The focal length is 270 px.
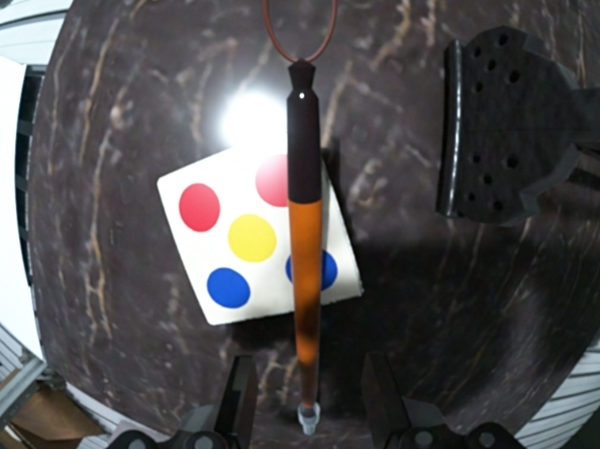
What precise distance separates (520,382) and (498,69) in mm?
285

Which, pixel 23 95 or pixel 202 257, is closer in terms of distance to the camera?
pixel 202 257

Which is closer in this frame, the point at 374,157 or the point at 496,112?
the point at 496,112

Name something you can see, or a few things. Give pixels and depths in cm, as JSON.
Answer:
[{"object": "black rack", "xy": [506, 147], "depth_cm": 7.6}, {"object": "brush", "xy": [311, 201], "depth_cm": 5.5}]

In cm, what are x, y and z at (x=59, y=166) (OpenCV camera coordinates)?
(-16.1, -3.9, 13.0)

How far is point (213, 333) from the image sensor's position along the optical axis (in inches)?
6.19

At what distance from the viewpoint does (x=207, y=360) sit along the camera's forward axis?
0.164 metres

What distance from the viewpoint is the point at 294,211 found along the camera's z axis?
0.185 feet

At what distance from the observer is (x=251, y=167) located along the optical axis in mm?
75

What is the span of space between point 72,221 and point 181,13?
0.486 ft

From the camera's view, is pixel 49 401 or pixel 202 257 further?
pixel 49 401

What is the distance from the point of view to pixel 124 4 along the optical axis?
0.103 m

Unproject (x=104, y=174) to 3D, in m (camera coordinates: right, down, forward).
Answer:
(-0.116, -0.030, 0.132)

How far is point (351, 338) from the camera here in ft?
0.514

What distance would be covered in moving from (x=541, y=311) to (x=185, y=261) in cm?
25.5

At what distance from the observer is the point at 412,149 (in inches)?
5.01

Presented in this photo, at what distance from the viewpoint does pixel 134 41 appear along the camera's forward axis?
111 mm

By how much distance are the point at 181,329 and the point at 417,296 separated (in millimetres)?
150
